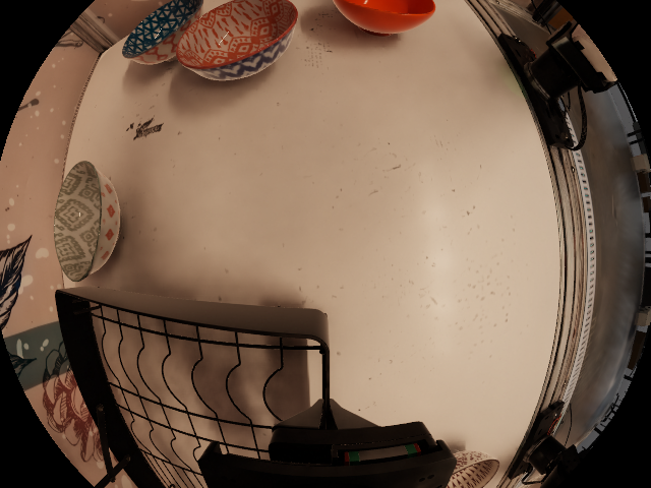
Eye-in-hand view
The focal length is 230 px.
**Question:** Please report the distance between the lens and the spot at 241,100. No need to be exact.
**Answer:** 0.19 m

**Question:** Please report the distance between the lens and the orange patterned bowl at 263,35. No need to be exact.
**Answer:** 0.17 m

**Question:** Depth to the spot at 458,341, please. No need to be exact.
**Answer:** 0.18 m

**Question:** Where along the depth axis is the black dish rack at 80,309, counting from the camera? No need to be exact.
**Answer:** 0.15 m

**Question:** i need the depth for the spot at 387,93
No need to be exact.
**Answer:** 0.19 m

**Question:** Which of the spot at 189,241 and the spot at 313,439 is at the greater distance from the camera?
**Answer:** the spot at 189,241

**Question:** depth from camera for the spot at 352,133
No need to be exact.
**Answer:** 0.19 m

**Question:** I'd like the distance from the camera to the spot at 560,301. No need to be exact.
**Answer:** 0.19 m

